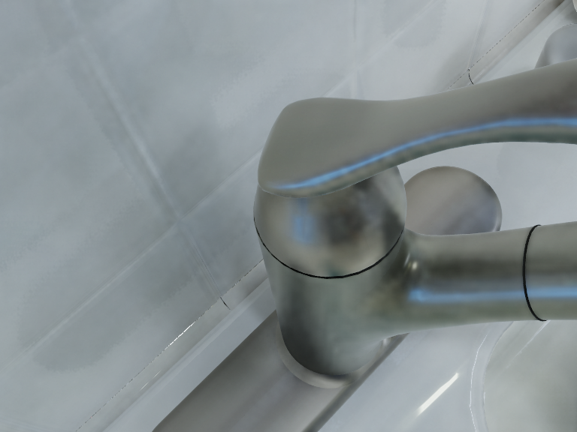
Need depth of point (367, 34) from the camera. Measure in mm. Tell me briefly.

Somewhere near 279 mm.

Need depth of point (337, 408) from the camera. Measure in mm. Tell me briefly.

Somewhere near 326 mm.

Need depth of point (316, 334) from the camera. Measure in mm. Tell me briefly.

Somewhere near 256 mm.

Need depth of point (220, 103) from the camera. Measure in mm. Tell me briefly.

Somewhere near 230 mm.

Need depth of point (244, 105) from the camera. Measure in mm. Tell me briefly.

Somewhere near 243 mm.

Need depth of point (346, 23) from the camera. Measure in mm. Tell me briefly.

Somewhere near 259 mm.

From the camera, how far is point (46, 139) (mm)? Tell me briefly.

Point (46, 139) sits about 179 mm away.

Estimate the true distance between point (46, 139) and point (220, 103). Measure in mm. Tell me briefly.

Best guess: 71 mm.

